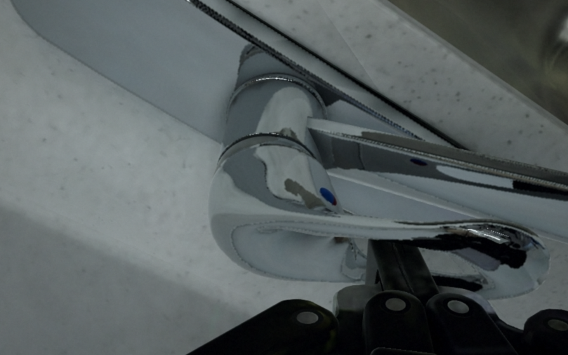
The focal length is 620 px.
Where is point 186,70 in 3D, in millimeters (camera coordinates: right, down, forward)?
(-41, -45, 266)

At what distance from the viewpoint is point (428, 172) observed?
0.21 meters

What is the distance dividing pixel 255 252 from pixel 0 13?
0.532 feet

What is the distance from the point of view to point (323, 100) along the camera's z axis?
0.27 metres

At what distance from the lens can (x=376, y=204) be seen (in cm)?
31.2

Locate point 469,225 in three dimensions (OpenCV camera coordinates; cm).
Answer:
(4.0, 1.0, 13.3)

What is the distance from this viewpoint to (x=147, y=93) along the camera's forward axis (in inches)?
10.83

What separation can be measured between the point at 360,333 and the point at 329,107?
162 mm

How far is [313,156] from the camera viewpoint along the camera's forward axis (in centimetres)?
24.0

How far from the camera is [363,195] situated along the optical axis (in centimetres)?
30.7

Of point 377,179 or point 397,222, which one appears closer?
point 397,222

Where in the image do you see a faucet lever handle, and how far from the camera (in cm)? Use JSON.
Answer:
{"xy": [279, 219], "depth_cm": 18.2}

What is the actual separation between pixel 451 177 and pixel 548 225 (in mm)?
34

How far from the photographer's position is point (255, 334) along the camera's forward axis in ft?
0.37

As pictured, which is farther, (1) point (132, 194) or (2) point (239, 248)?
(1) point (132, 194)

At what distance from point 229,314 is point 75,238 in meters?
0.10

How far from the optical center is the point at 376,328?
116mm

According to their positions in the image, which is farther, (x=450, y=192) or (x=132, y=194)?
(x=132, y=194)
